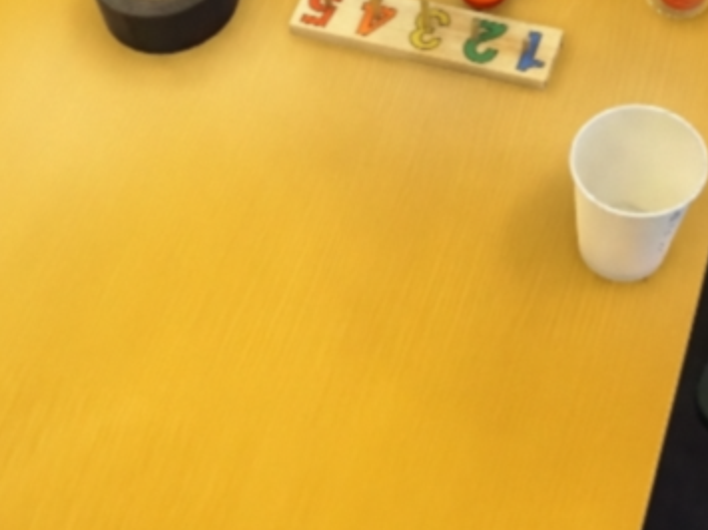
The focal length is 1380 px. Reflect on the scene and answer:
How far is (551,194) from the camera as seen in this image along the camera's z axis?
3.376 feet

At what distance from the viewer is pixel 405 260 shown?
1008 mm

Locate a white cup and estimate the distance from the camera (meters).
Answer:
(637,158), 0.970 meters

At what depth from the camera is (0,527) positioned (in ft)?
3.023

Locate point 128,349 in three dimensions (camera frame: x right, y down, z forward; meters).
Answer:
(-0.161, 0.060, 0.984)

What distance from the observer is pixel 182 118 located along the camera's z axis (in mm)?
1086

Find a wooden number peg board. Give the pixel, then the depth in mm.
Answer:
(340,10), 1117 mm

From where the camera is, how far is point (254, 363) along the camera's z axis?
972 mm

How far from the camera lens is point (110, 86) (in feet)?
3.632

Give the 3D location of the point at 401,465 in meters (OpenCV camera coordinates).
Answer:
(0.031, 0.133, 0.928)

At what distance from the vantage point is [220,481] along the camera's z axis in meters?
0.929

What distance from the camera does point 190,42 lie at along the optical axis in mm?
1115
